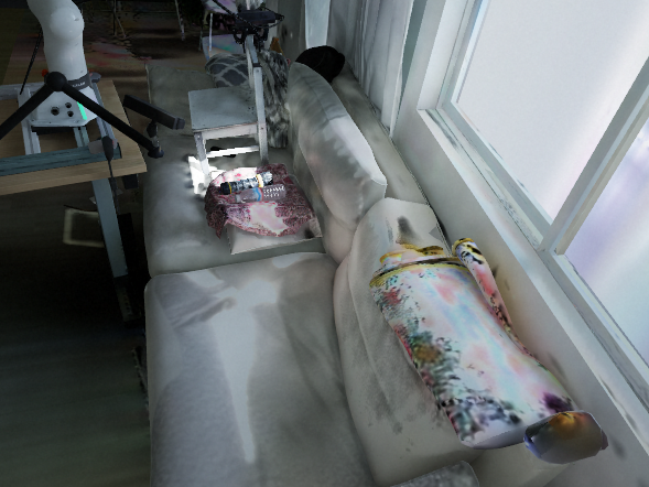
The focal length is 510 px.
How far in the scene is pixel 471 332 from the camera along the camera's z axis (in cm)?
125.4

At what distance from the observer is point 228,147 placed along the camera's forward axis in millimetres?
2366

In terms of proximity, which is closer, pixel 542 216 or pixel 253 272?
pixel 542 216

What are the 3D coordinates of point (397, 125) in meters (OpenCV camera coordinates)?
(0.293, -0.478, 2.056)

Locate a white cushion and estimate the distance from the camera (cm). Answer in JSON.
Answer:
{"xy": [249, 240], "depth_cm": 178.9}

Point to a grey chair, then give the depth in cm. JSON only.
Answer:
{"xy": [222, 119], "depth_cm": 204.2}

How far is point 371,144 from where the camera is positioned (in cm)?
199.9

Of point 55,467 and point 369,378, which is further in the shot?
point 55,467

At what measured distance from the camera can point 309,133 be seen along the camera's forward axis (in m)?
2.047

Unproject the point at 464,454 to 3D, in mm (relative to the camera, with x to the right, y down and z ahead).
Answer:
(338, 509, 1229)

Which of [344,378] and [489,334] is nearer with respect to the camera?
[489,334]

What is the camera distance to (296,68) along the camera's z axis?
2260 millimetres

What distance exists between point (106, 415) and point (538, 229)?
5.231 feet

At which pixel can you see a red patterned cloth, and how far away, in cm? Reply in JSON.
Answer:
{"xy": [270, 222], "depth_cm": 182.2}

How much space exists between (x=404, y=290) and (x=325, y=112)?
3.076 ft

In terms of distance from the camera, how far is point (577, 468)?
3.818 feet

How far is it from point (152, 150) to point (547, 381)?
1.142 meters

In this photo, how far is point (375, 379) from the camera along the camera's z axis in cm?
140.2

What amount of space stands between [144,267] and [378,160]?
1216 millimetres

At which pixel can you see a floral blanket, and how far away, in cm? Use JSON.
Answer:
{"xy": [474, 376], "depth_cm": 114.1}

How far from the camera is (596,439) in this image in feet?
3.188
